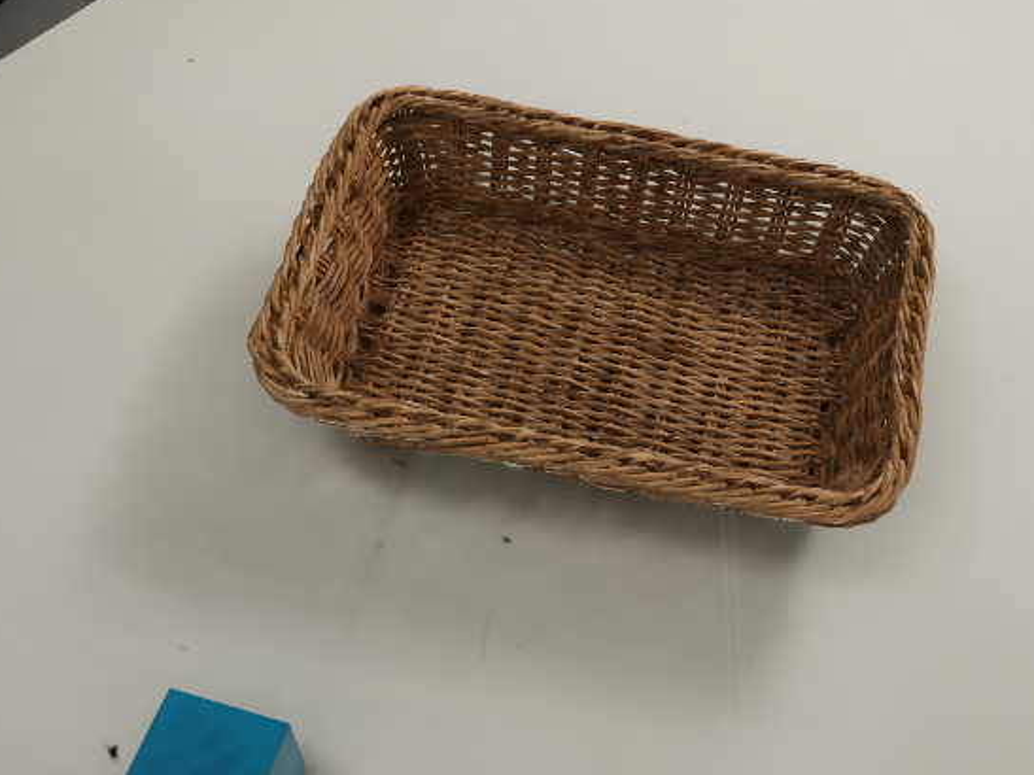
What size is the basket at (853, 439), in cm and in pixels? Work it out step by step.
Actual size ~ 29.7 cm
Edges: (287, 242), (924, 364)
Size in pixels = sqrt((924 - 287)**2 + (364 - 242)**2) = 649 px
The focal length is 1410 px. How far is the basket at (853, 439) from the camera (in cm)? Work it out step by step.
Depth = focal length * actual size / size in pixels = 1410 * 29.7 / 649 = 64.5 cm
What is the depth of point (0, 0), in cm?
117.5
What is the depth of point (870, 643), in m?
0.633
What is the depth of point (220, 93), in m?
0.783
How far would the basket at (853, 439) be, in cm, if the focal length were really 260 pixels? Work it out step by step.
Depth = focal length * actual size / size in pixels = 260 * 29.7 / 649 = 11.9 cm
